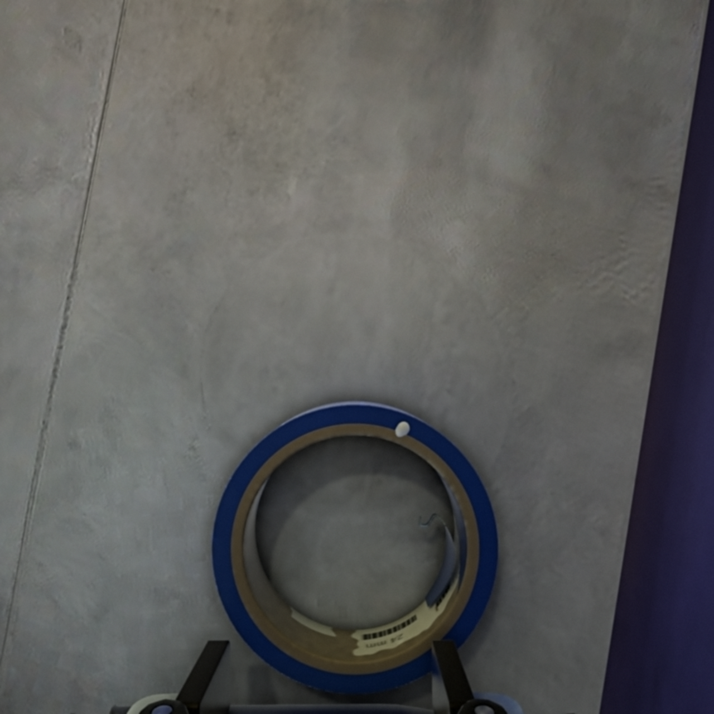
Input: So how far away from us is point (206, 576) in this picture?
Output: 8.5 inches
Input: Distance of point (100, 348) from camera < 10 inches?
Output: Yes
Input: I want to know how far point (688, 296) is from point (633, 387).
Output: 2.6 inches
